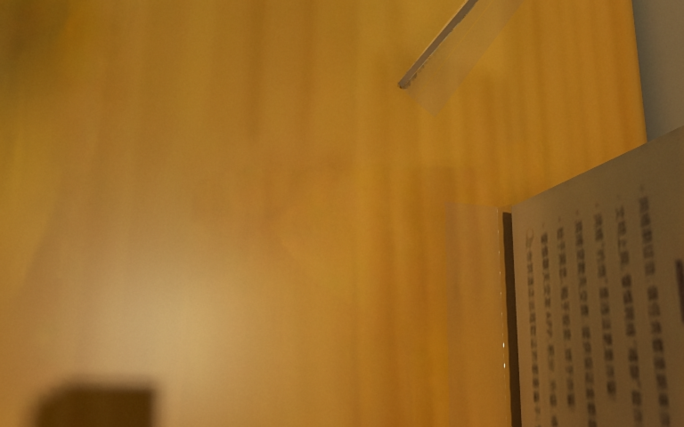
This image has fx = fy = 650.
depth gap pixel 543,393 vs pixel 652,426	0.044m
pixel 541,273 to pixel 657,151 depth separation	0.045m
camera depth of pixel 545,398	0.202m
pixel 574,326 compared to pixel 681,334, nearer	pixel 681,334
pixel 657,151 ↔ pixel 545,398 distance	0.084m
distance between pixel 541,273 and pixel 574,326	0.024m
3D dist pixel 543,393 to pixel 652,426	0.046m
